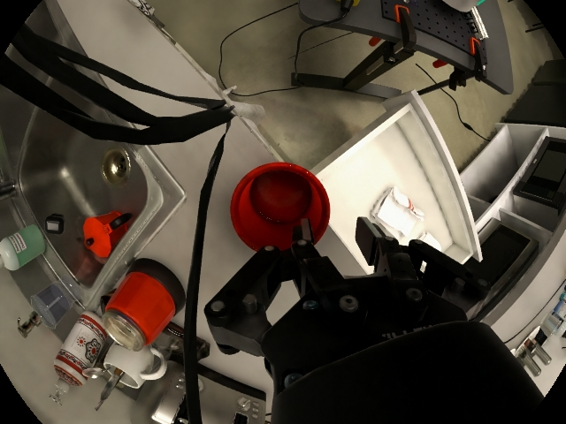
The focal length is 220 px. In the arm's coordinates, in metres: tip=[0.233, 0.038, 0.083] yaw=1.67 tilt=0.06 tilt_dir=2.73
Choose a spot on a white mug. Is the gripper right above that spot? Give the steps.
White mug: pixel (141, 360)
Spot straight below the gripper: (325, 216)
Error right in the picture ≈ -0.324 m
Error up in the picture ≈ -0.294 m
Picture right, in the arm's axes = (cos(yaw), sin(yaw)) = (cos(1.67), sin(1.67)) = (-0.099, 0.995)
Picture up, in the arm's axes = (-sin(yaw), cos(yaw)) = (-0.995, -0.099)
Move = error right · picture right + error up · picture up = -0.324 · (-0.099, 0.995) + (-0.294) · (-0.995, -0.099) = (0.325, -0.293) m
Goal = tip + move = (0.233, 0.038) + (0.325, -0.293) = (0.558, -0.255) m
Length of the move = √(0.325² + (-0.293)²) = 0.438 m
Lined up (within 0.02 m)? 0.438 ≥ 0.02, so no
